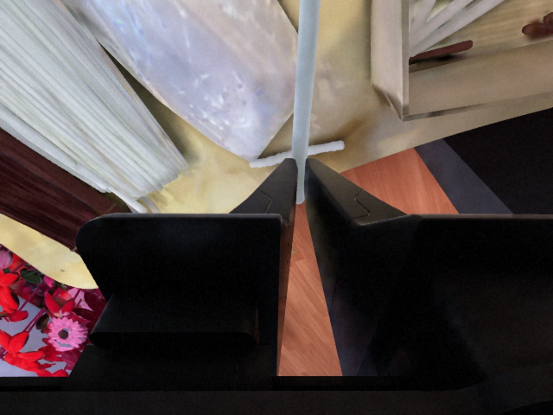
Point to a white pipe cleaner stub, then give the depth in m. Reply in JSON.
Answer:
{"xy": [263, 161], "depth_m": 0.213}

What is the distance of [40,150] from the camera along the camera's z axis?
0.229 metres

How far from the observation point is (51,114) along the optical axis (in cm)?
16.7

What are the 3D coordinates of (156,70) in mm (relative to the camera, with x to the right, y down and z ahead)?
(-77, -89, 179)

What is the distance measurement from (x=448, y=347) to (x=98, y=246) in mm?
49

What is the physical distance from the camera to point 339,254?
7.0 cm

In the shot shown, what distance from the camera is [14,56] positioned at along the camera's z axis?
14.8cm

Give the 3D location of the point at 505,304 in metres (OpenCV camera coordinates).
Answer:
(0.030, 0.013, 0.036)

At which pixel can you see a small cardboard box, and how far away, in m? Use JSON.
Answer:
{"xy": [524, 68], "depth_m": 0.141}

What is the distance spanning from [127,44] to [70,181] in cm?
12.9

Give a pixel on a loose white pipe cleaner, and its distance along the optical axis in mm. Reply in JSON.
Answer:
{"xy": [299, 153], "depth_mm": 102}

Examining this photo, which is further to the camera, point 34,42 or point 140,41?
point 140,41

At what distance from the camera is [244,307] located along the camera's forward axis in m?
0.043

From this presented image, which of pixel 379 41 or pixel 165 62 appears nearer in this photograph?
pixel 379 41

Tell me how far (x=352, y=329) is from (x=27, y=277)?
83.7 centimetres

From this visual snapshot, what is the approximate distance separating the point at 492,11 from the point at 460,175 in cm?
27.1

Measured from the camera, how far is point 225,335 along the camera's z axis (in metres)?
0.040

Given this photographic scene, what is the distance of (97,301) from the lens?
0.667m

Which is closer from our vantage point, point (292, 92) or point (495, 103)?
point (495, 103)

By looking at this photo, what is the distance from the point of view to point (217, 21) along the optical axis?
0.160 meters
